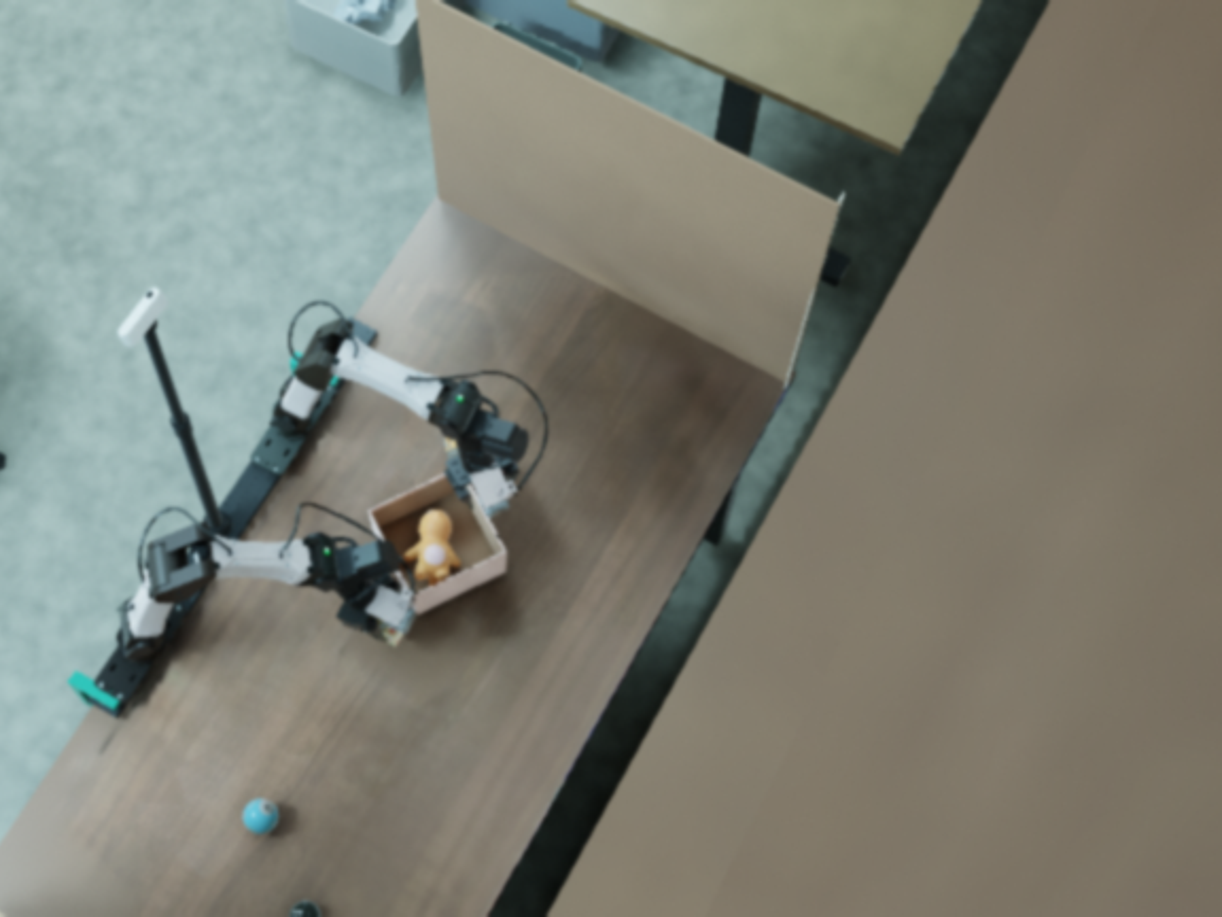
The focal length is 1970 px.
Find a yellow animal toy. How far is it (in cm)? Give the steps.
Position in the image: (429, 561)
Edges: (423, 579), (450, 522)
Size in the image = √((450 − 423)² + (579 − 522)²) = 63 px
Real size ≈ 11.8 cm
Depth = focal length × real size ÷ size in the image = 1970 × 11.8 ÷ 63 = 369.0 cm
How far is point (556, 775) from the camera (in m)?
3.413
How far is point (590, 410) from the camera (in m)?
3.681
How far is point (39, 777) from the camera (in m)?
4.158
